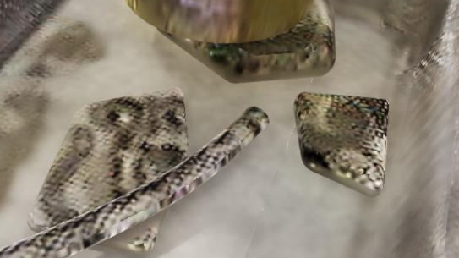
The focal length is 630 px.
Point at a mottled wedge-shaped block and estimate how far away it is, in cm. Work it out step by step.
Location: (343, 157)
Edge pixels: (298, 141), (386, 148)
Size in the image = sqrt((386 - 298)^2 + (148 - 141)^2) = 88 px
Physical size ≈ 3.2 cm
Depth = focal length * physical size / size in the image = 630 * 3.2 / 88 = 22.9 cm
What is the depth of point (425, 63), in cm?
27.3
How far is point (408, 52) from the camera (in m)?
0.293
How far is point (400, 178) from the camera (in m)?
0.229
